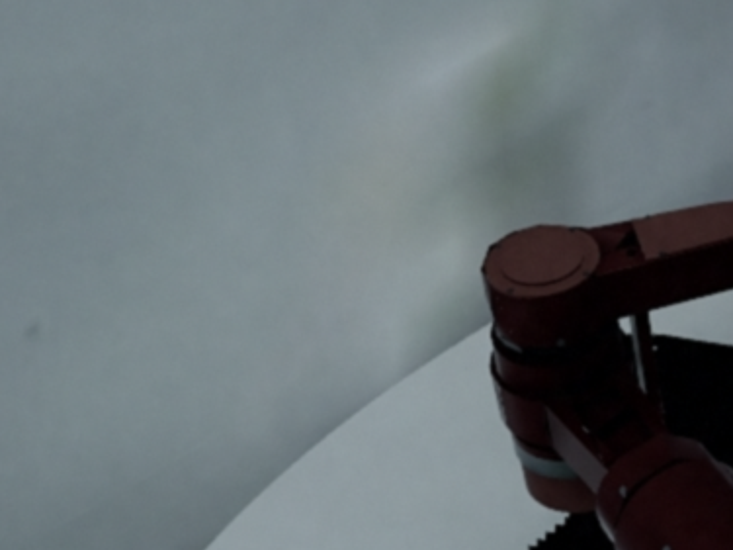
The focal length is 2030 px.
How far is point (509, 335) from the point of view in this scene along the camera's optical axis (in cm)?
106.5

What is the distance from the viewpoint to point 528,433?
109.5cm

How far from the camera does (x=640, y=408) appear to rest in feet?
3.473

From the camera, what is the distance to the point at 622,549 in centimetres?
98.9

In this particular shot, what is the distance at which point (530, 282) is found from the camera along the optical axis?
3.433 ft

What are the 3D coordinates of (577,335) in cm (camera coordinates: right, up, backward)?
(11.0, -3.2, -105.5)

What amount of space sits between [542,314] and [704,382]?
0.380 metres

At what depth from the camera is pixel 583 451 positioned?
1045 millimetres

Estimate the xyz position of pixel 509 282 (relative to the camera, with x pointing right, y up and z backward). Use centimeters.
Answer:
(7.4, -0.4, -105.3)

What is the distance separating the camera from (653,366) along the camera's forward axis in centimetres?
109.6

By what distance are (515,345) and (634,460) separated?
10.1 centimetres

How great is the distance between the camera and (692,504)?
3.158ft

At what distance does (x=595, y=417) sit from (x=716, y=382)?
34.9cm

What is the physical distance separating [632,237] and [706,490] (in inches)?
6.43

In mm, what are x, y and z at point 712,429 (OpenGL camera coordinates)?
(233, -104, -1358)

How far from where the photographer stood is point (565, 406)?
42.02 inches
